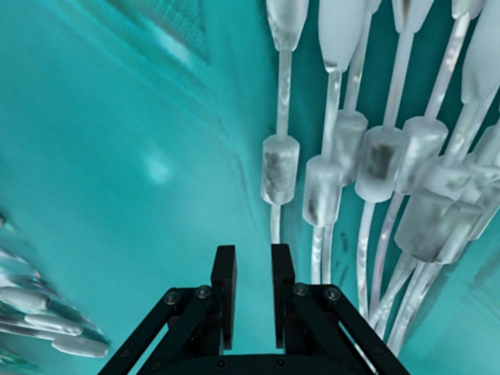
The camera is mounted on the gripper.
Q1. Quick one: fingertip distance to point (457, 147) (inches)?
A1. roughly 3.7in

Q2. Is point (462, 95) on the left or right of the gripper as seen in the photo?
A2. right

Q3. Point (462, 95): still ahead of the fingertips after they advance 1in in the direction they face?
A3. no

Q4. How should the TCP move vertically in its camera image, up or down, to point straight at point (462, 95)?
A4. up

